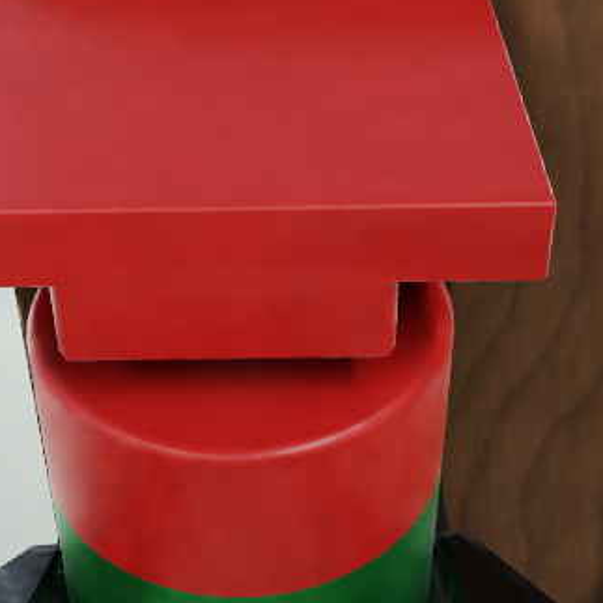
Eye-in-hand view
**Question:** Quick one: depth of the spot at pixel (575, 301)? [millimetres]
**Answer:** Approx. 105 mm.

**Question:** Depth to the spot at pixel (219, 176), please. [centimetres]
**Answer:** Approx. 6.2 cm.

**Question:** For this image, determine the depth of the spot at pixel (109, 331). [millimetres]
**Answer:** Approx. 64 mm.

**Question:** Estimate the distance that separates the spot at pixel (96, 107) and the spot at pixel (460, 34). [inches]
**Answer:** Approx. 0.9 in.

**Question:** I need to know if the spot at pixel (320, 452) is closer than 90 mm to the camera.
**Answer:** Yes.

